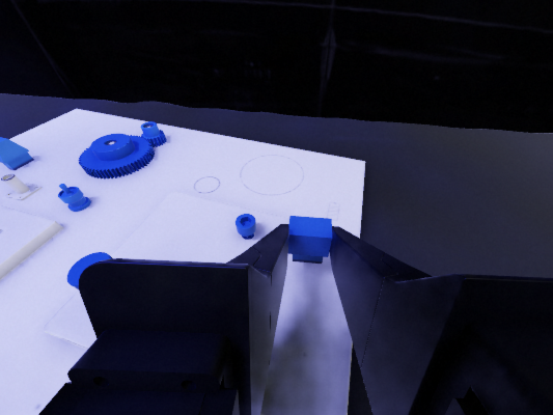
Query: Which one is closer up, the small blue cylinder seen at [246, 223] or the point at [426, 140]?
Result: The small blue cylinder seen at [246, 223].
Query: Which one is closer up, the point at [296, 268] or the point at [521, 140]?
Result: The point at [296, 268].
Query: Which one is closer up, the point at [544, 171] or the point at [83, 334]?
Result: The point at [83, 334].
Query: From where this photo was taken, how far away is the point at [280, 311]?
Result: 11.8 cm.
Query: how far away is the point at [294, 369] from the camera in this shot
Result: 10.1 cm.
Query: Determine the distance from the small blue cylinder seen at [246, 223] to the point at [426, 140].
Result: 26.4 cm.
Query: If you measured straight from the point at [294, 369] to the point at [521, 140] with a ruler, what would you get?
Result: 39.2 cm.
